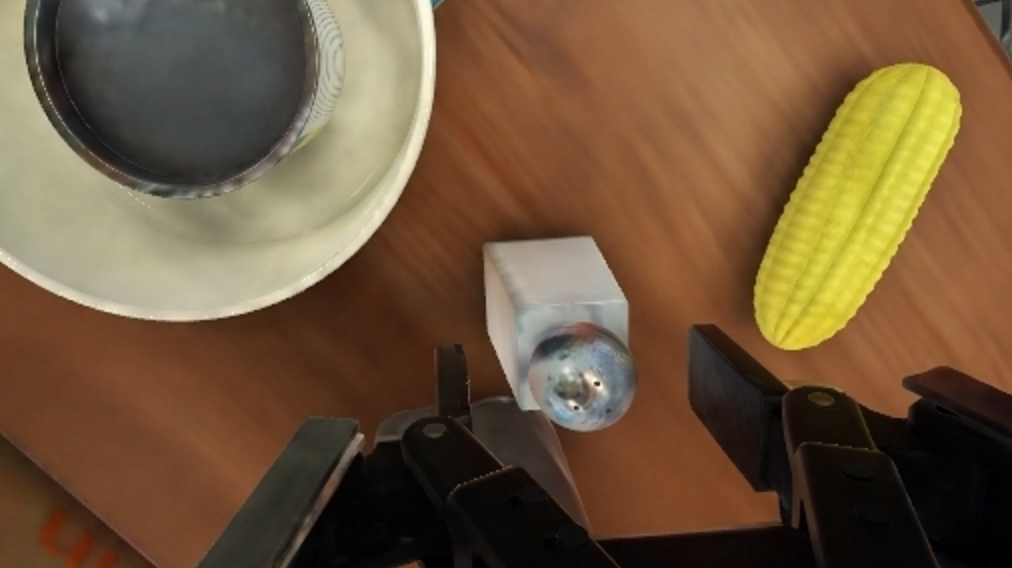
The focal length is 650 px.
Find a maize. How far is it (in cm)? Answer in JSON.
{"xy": [901, 163], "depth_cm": 18.3}
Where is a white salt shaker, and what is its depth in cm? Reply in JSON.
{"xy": [567, 373], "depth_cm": 14.6}
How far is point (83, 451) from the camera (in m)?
0.237
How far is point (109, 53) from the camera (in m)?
0.152
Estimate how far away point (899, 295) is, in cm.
22.6
